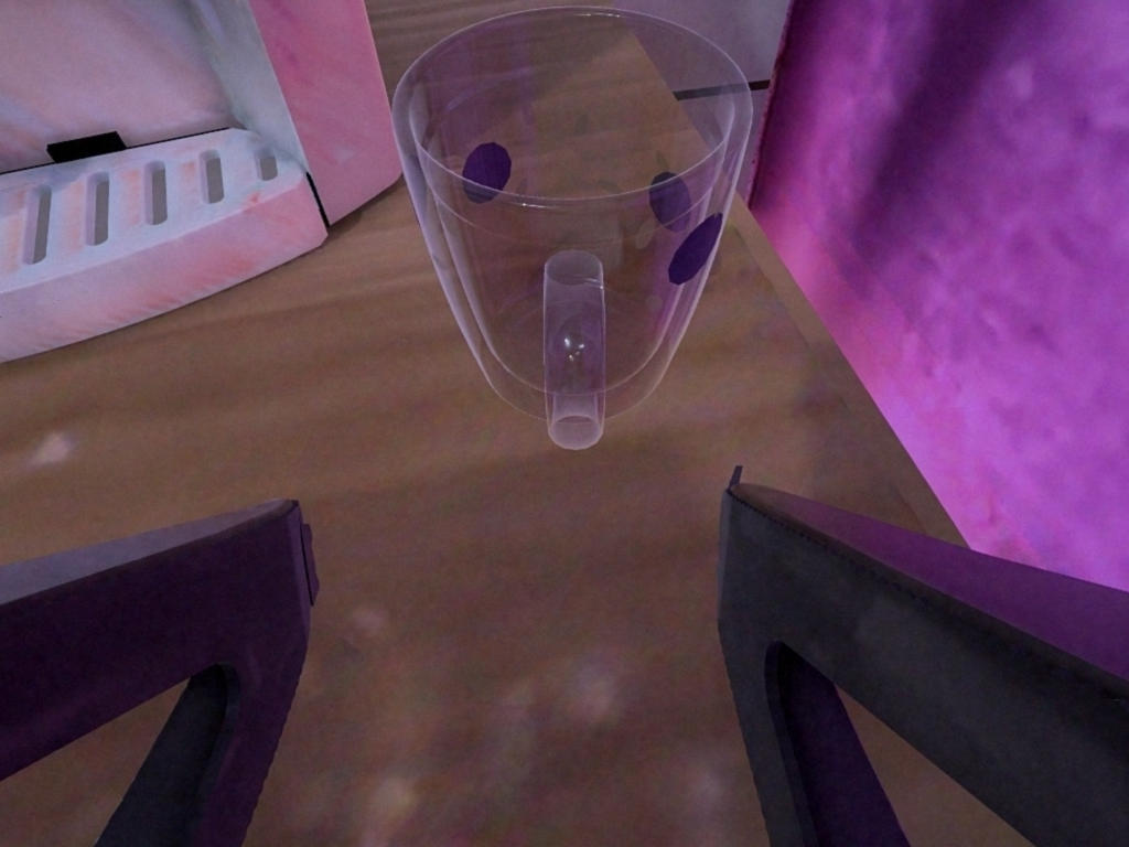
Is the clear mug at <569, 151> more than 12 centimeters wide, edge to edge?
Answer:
No
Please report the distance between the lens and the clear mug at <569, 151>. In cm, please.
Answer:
Around 18.3 centimeters
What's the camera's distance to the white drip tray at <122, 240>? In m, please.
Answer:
Around 0.199 meters
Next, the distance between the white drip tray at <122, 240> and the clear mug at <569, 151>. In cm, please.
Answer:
Around 13.5 centimeters
